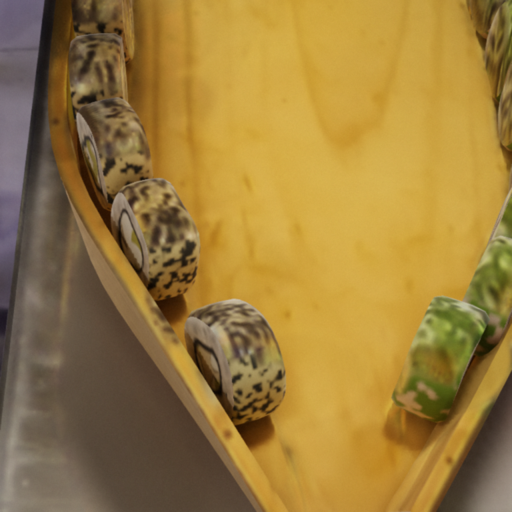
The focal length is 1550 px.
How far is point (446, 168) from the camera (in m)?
0.642
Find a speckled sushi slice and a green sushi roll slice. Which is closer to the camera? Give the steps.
Speckled sushi slice: pixel (121, 154), depth ≈ 58.4 cm
Green sushi roll slice: pixel (444, 361), depth ≈ 52.8 cm
Depths: 52.8 < 58.4
Closer to the camera: green sushi roll slice
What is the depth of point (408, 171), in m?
0.640
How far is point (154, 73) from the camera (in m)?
0.673
